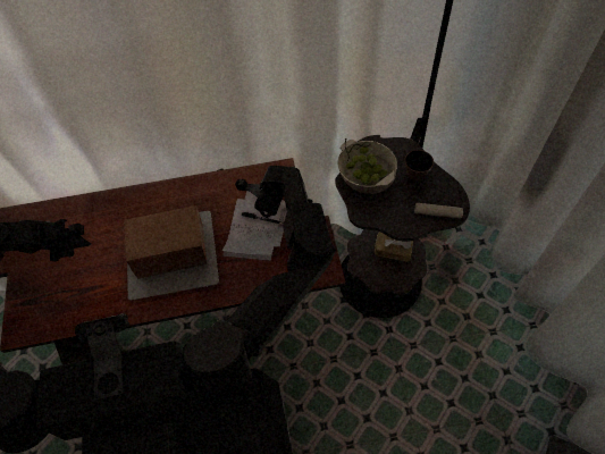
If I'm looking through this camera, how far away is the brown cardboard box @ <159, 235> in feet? 5.0
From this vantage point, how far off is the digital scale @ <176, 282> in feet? 5.2
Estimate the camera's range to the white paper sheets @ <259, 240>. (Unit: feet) 5.4
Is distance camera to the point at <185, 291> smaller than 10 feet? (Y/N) Y
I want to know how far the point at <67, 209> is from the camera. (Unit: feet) 5.7
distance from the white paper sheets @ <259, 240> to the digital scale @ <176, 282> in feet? 0.9
